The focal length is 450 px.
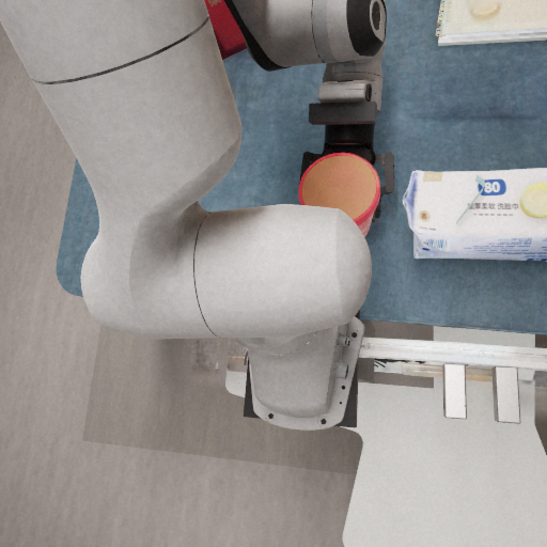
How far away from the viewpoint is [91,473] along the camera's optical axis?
1.561 metres

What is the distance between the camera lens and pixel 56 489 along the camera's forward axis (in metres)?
1.583

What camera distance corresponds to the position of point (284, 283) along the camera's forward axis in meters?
0.328

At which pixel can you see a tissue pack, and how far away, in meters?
(490, 239), 0.587 meters

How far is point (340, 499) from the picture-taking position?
132.0 cm

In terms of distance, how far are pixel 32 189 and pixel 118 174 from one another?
77.69 inches

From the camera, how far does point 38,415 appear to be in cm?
167.8

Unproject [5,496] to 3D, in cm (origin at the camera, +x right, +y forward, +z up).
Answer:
(-96.6, 163.3, -80.4)

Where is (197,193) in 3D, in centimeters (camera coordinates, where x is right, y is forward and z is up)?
(-4.9, 28.9, 5.1)

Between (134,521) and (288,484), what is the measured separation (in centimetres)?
54.1

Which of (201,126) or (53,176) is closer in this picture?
(201,126)

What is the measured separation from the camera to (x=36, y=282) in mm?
1835

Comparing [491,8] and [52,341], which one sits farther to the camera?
[52,341]

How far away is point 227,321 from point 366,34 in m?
0.418

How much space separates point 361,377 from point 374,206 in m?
0.400

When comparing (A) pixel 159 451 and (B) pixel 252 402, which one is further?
(A) pixel 159 451

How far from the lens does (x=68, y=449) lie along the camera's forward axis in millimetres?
1608

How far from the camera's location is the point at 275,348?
1.637 ft
